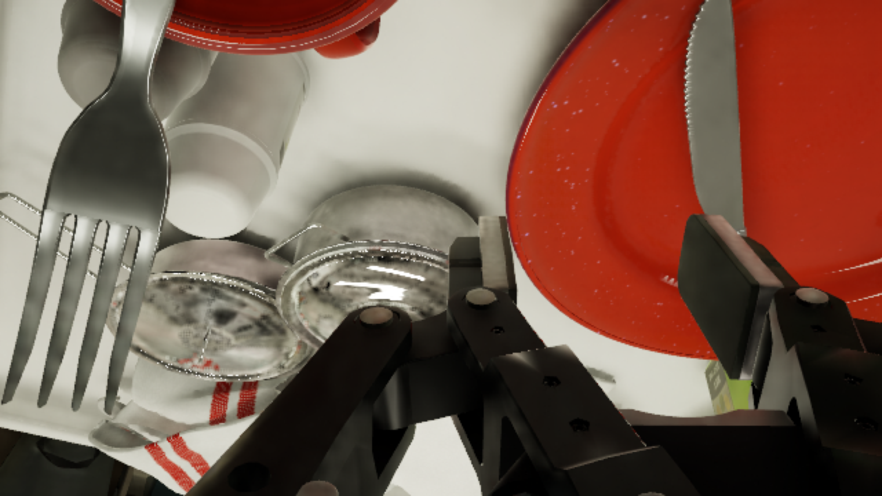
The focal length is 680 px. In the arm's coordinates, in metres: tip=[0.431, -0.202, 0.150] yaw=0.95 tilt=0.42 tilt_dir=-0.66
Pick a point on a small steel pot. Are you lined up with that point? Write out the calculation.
Small steel pot: pixel (411, 230)
Where the gripper would land: (564, 64)
Gap right in the picture ≈ -0.054 m
Gap up in the picture ≈ -0.078 m
Picture right, in the arm's axes = (cos(yaw), sin(yaw)) = (cos(0.95), sin(0.95)) = (0.582, 0.813)
Picture up, in the arm's axes = (-sin(yaw), cos(yaw)) = (-0.813, 0.582)
Move = gap right × picture right + gap up × picture up = -0.054 × (0.582, 0.813) + (-0.078) × (-0.813, 0.582) = (0.032, -0.089) m
Target = tip + move = (0.431, -0.202) + (0.032, -0.089) = (0.463, -0.291) m
Distance to move = √(0.032² + (-0.089)²) = 0.095 m
Lined up (within 0.02 m)? 0.095 ≥ 0.02, so no
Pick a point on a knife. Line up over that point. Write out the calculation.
Knife: pixel (711, 152)
Where the gripper would land: (564, 64)
Gap right in the picture ≈ 0.059 m
Gap up in the picture ≈ -0.043 m
Picture right, in the arm's axes = (cos(yaw), sin(yaw)) = (cos(0.95), sin(0.95)) = (0.582, 0.813)
Picture up, in the arm's axes = (-sin(yaw), cos(yaw)) = (-0.813, 0.582)
Move = gap right × picture right + gap up × picture up = 0.059 × (0.582, 0.813) + (-0.043) × (-0.813, 0.582) = (0.069, 0.023) m
Target = tip + move = (0.431, -0.202) + (0.069, 0.023) = (0.500, -0.179) m
Distance to move = √(0.069² + 0.023²) = 0.073 m
Lined up before moving (within 0.02 m)? 0.073 ≥ 0.02, so no
